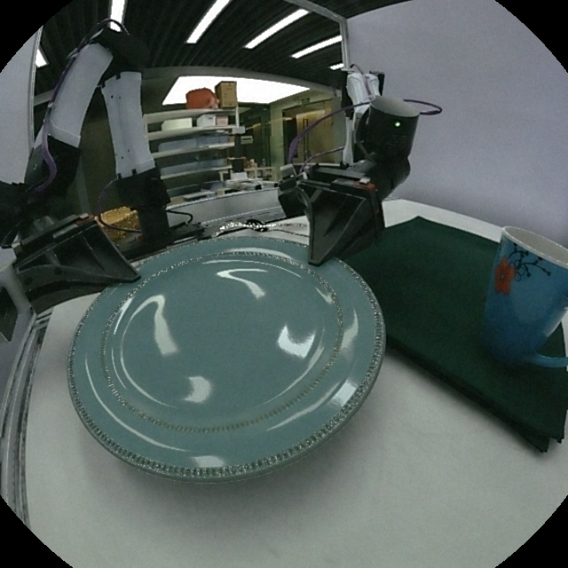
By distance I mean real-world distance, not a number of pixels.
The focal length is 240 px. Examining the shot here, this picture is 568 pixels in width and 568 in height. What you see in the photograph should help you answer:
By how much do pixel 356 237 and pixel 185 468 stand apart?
0.214m

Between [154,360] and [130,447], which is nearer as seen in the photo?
[130,447]

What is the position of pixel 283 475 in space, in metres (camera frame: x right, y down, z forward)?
(0.000, 0.105, 0.105)

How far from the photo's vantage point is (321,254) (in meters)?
0.206

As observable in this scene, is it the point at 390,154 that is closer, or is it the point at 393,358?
the point at 393,358

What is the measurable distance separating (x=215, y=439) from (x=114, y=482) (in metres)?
0.092

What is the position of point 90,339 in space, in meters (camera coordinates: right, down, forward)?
(-0.134, 0.038, 0.128)

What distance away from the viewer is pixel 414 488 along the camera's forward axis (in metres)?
0.087

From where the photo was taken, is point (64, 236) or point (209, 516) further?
point (64, 236)

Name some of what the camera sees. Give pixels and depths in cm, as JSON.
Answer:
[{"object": "blue mug", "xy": [523, 266], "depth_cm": 10.7}, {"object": "light teal plate", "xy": [162, 374], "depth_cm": 12.3}]

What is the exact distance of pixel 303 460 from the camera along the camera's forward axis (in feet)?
0.372

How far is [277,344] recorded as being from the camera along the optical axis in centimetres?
14.4

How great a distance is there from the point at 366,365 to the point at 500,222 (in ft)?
2.909

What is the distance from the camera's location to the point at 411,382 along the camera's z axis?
0.154 meters

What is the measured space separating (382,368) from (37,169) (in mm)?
418

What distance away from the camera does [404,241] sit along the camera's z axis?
0.402m

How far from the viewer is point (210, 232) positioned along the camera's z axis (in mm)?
503

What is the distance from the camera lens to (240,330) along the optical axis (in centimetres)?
15.6
